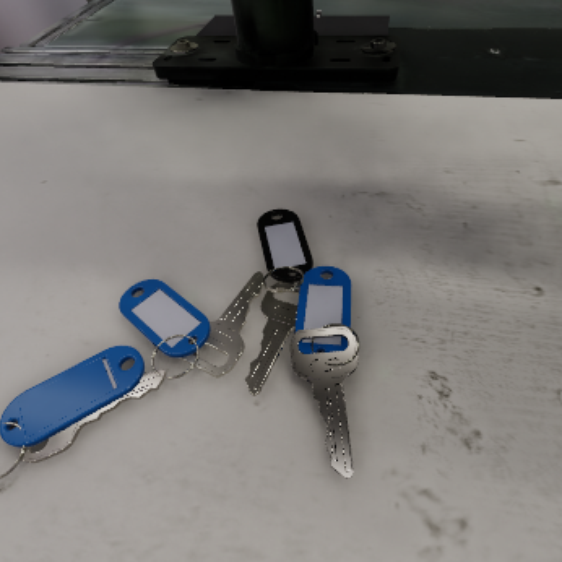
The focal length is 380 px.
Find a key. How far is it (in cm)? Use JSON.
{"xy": [312, 332], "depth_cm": 14.5}
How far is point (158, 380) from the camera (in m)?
0.143
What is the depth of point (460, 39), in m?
0.341
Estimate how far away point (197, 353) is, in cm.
14.5
